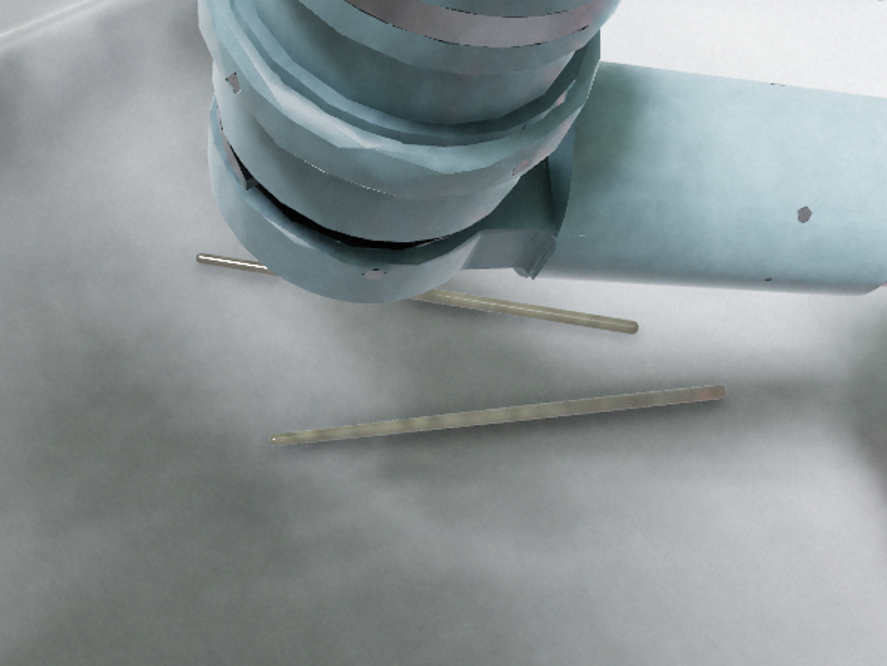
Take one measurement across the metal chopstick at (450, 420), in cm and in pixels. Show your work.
Real size ≈ 17.9 cm
Opposite edges: (269, 440), (726, 390)
Size in pixels = sqrt((726 - 269)^2 + (440 - 390)^2) = 460 px
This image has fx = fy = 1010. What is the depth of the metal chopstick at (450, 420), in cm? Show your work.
Depth = focal length * real size / size in pixels = 1010 * 17.9 / 460 = 39.3 cm
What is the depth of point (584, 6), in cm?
13.9
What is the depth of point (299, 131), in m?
0.158
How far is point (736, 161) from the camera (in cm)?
21.3
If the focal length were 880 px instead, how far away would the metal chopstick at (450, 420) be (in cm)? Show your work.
Depth = focal length * real size / size in pixels = 880 * 17.9 / 460 = 34.2 cm
